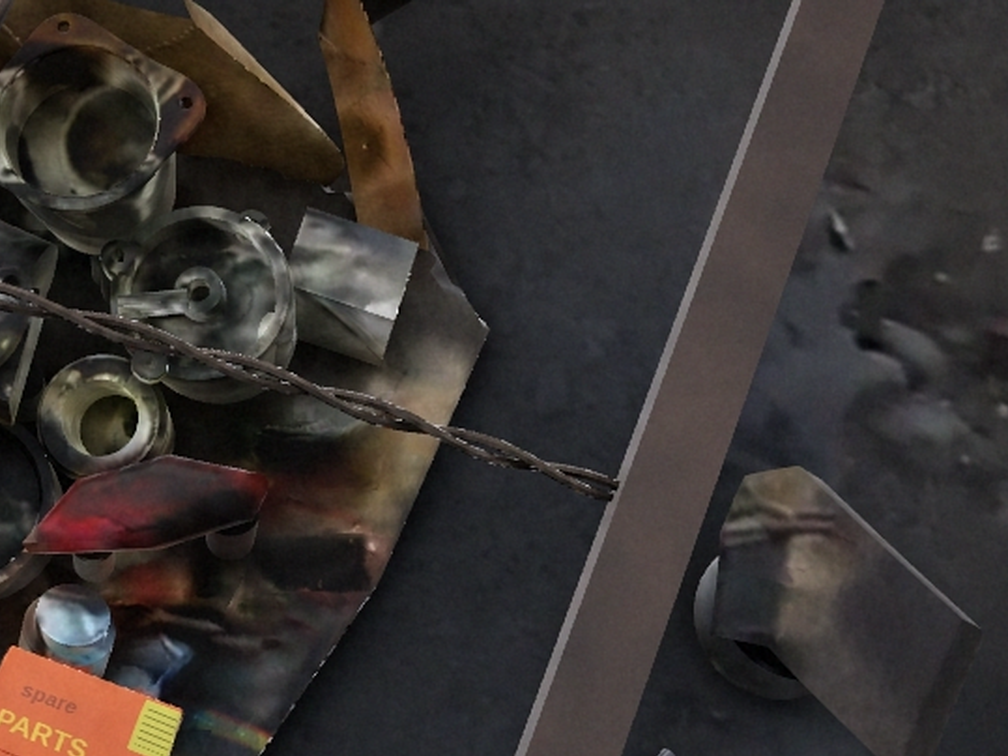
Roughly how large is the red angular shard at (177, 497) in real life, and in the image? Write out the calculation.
Real span ~ 7.9 cm
Edges: (24, 539), (261, 475)
Apparent span = sqrt((261 - 24)**2 + (539 - 475)**2) = 245 px
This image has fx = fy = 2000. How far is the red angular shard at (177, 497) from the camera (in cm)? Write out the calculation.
Distance from the camera = focal length * real span / apparent span = 2000 * 7.9 / 245 = 64.5 cm
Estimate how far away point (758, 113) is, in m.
0.524
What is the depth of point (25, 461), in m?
0.669
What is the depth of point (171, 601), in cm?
67.9
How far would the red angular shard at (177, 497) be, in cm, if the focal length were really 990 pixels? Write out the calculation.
Distance from the camera = focal length * real span / apparent span = 990 * 7.9 / 245 = 31.9 cm
